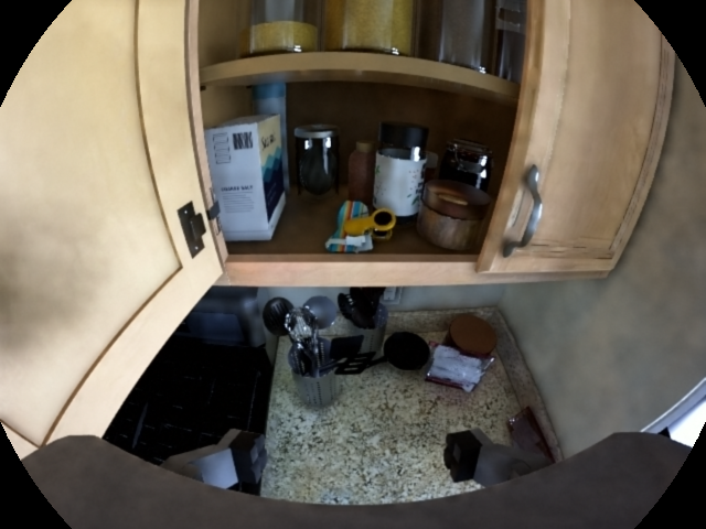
Q1. If I'm looking through this camera, how far away is the spatula seen at 365,362? Answer in cm. Tell me briefly.
A1. From where the picture was taken, the spatula seen at 365,362 is about 50.3 centimetres away.

Q2. What's the z-distance of the small packet seen at 363,229 from the camera? Answer in cm. Tell me briefly.
A2. The camera sees the small packet seen at 363,229 at a depth of 35.6 centimetres.

Q3. How far is the round wooden box seen at 439,214 from me, looking through this camera? Answer in cm. Tell me briefly.
A3. The distance between the lens and the round wooden box seen at 439,214 is 34.9 centimetres.

